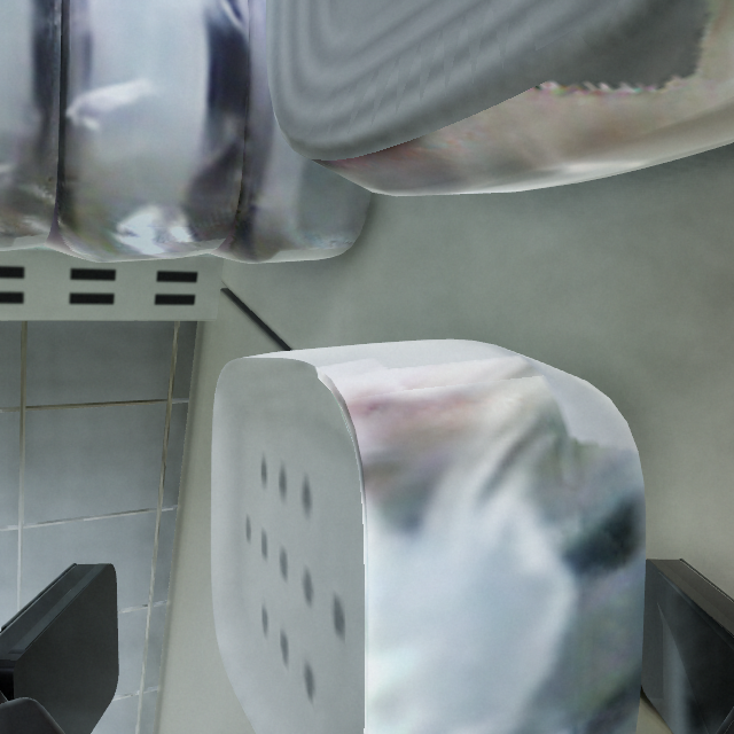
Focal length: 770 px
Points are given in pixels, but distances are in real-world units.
line length point column 290, row 233 to point column 278, row 46 - 7 centimeters
distance camera to point column 267, row 546 - 17 centimeters
camera-nearest of point column 130, row 112 and point column 361, row 718 - point column 361, row 718
point column 290, row 233 z-depth - 21 centimeters
point column 290, row 391 depth (from camera) - 14 centimeters
lens-to-point column 278, row 46 distance - 14 centimeters
